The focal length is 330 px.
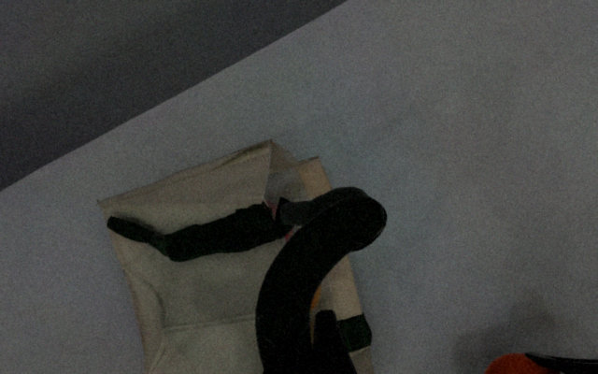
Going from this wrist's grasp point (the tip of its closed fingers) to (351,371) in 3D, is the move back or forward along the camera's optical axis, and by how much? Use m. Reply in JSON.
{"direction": "back", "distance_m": 0.026}

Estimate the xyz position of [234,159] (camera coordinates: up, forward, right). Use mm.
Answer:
(24, 290, -57)

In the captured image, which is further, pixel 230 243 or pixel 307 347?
pixel 230 243

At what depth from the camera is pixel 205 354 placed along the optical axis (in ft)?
0.998

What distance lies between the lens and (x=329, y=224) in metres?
0.093

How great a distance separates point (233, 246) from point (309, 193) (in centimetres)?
14.8

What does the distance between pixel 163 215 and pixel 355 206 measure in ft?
0.886

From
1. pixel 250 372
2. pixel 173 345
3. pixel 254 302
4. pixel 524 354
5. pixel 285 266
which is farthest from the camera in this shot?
pixel 524 354

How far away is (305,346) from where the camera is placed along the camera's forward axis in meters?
0.105

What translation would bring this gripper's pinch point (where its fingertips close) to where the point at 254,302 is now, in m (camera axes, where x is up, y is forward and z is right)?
(-0.043, 0.149, -0.039)

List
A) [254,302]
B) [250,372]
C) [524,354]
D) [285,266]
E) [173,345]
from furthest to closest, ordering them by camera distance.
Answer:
[524,354] > [173,345] > [250,372] > [254,302] > [285,266]

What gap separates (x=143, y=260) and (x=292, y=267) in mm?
327

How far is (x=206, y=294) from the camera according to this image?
0.294 meters

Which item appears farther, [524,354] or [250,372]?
[524,354]

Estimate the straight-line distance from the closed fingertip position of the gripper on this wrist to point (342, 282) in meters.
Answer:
0.304

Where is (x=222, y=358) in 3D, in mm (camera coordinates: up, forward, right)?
(-156, 297, -69)

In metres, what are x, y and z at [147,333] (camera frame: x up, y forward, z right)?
(-0.168, 0.376, -0.175)

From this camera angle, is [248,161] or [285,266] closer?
[285,266]

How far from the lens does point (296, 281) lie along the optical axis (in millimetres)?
96

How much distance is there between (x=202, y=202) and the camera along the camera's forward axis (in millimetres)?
276

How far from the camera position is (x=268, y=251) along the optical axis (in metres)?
0.266

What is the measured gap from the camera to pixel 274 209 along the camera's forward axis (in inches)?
14.49

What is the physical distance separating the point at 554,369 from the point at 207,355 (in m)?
0.341

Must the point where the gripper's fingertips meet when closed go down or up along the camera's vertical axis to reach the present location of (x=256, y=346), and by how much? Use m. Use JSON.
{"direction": "down", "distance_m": 0.083}

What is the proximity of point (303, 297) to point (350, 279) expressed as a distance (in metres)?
0.324

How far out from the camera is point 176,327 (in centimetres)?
30.3
